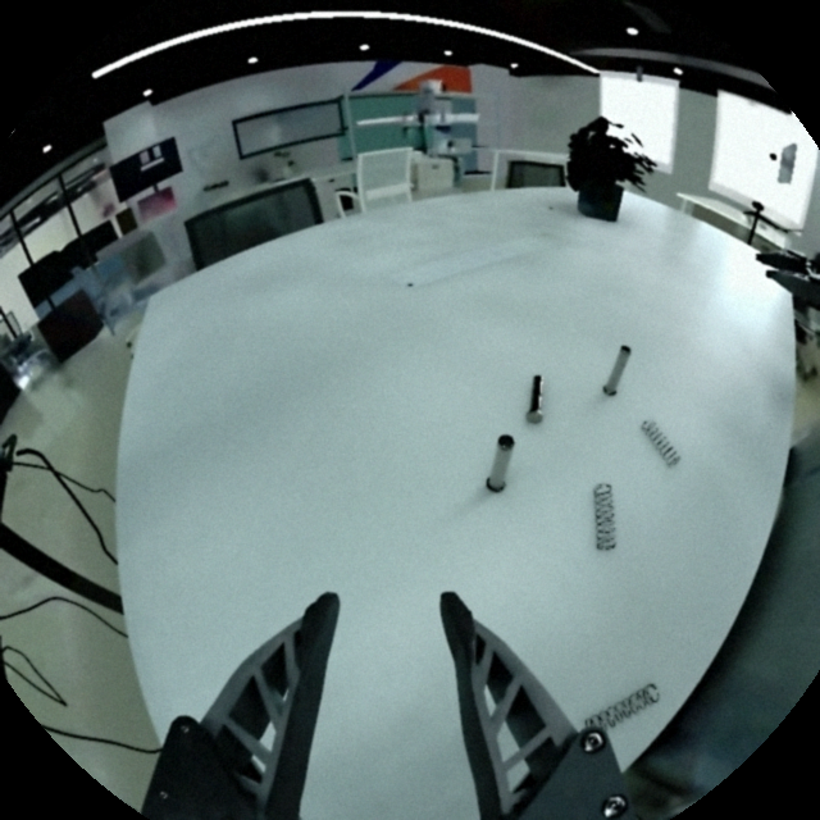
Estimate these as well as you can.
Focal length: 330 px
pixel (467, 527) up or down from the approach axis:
down
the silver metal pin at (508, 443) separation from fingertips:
5.7 inches
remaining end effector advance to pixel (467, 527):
4.9 inches
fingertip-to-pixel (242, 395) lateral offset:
left: 7.5 inches
